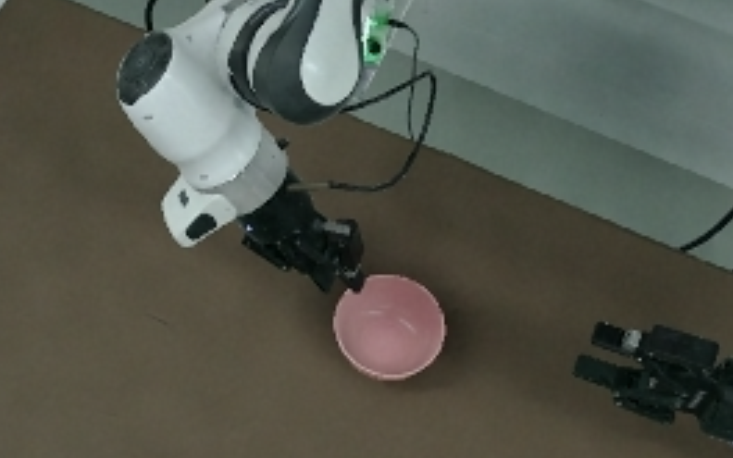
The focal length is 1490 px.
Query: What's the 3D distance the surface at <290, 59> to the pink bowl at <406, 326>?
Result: Around 0.48 m
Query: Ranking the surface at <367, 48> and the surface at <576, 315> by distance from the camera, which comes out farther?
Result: The surface at <367, 48>
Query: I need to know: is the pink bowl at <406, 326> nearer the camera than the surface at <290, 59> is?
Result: Nope
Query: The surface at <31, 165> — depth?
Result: Around 1.72 m
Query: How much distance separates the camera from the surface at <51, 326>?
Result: Around 1.63 m
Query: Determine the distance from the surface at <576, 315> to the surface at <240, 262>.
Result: Around 0.38 m
